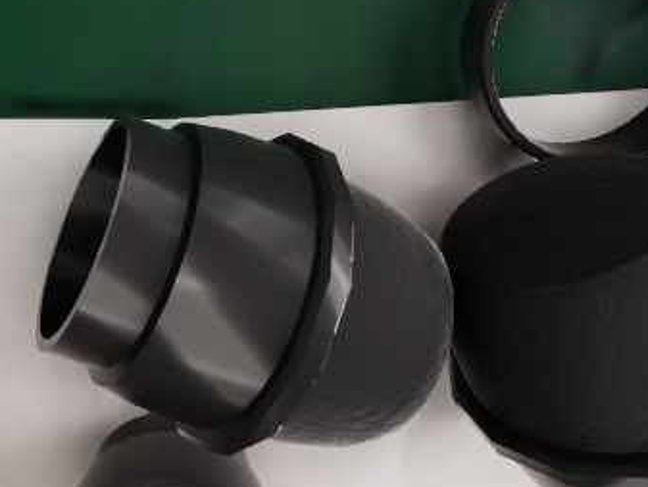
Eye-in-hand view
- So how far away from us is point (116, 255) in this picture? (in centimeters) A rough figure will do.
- Around 7 cm
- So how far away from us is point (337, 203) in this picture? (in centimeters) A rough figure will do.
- Around 9 cm
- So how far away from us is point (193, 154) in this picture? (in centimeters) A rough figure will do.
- Around 8 cm
